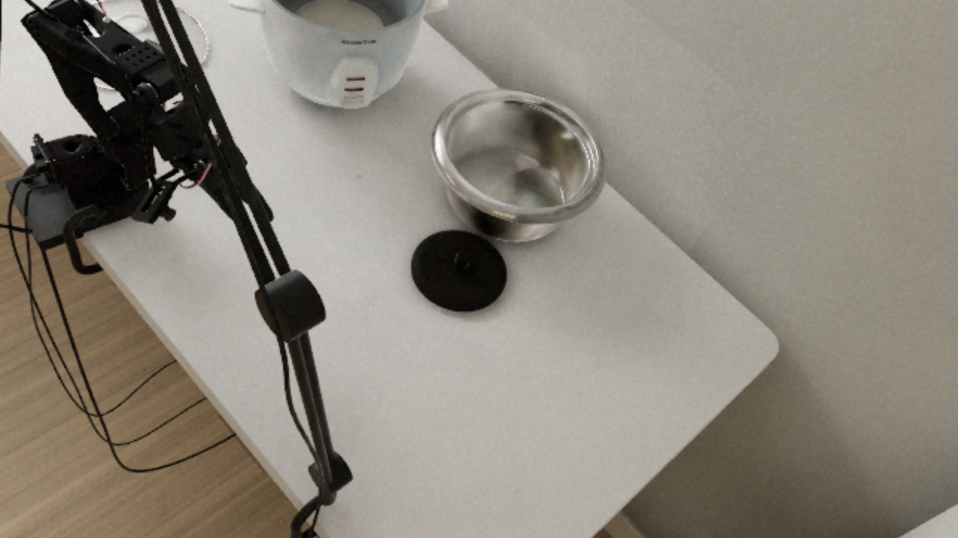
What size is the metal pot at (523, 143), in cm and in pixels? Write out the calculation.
Real size ≈ 20.8 cm
Opposite edges: (483, 89), (553, 229)
Size in the image = √((553 - 483)² + (229 - 89)²) = 157 px
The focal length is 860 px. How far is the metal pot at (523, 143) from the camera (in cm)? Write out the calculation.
Distance = focal length · real size / size in the image = 860 · 20.8 / 157 = 113.9 cm
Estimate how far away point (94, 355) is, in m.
1.684
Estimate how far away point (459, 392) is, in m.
0.984
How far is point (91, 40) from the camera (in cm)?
85.1
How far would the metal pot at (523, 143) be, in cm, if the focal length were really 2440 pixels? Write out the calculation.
Distance = focal length · real size / size in the image = 2440 · 20.8 / 157 = 323.3 cm
